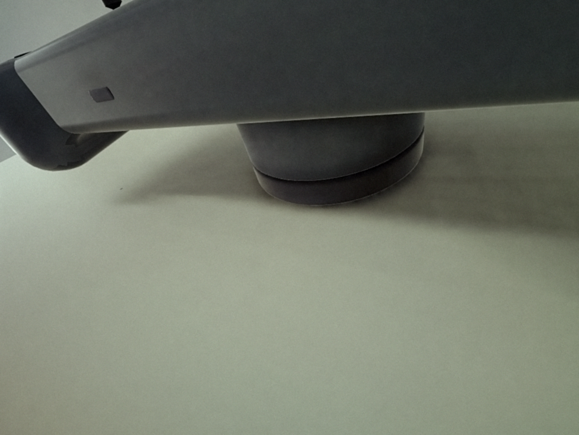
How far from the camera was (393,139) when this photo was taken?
74mm

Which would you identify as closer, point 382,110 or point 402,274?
point 382,110

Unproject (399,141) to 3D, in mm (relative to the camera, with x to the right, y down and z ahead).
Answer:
(32, -22, 76)

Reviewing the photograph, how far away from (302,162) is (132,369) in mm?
68

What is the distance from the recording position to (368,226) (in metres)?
0.075

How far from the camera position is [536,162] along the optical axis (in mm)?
77

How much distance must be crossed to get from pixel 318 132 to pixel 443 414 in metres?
0.063

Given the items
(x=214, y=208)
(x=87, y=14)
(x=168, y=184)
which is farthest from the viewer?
(x=87, y=14)

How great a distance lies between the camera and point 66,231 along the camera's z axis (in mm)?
122

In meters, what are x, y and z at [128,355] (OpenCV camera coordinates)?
(-0.040, 0.034, 0.064)

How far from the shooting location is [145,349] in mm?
64

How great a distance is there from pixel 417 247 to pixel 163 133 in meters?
0.202

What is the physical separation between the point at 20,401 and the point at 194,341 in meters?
0.044

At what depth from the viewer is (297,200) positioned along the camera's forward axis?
0.289 ft

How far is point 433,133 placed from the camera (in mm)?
103

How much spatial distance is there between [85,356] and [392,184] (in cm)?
9.9

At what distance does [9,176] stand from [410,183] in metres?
0.318

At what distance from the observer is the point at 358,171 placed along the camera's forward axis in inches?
3.02

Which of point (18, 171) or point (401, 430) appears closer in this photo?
point (401, 430)

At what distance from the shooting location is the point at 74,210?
137 mm

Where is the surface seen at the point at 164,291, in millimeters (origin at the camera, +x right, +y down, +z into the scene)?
(-37, 22, 77)

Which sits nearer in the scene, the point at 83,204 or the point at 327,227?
the point at 327,227

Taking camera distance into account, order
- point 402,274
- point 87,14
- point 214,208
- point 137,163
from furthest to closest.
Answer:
point 87,14 > point 137,163 > point 214,208 > point 402,274
